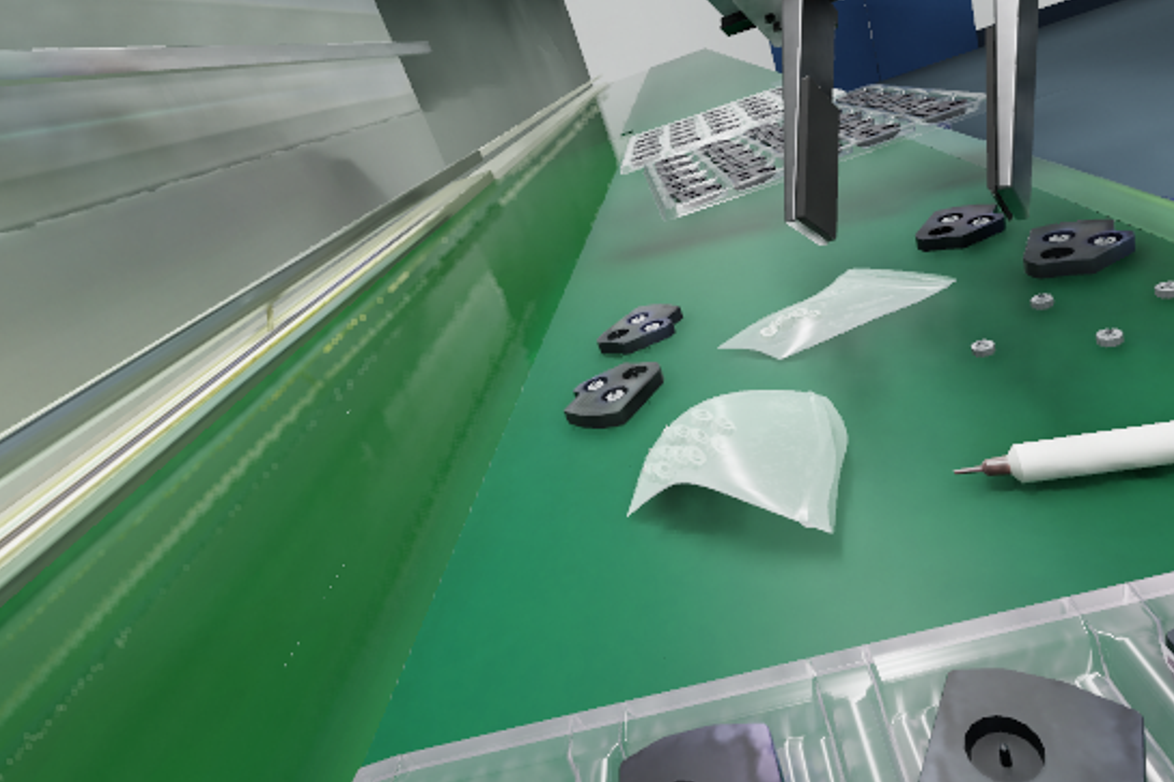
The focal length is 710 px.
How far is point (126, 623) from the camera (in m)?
0.30
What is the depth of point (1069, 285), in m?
0.30
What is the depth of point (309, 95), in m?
0.98
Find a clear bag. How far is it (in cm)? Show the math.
Position in the image: (841, 304)
Endpoints: (733, 348), (915, 272)
Span in pixels = sqrt((915 - 733)^2 + (348 - 272)^2) = 197 px
Real span: about 9.5 cm
Distance = focal length * real span / span in pixels = 710 * 9.5 / 197 = 34.2 cm
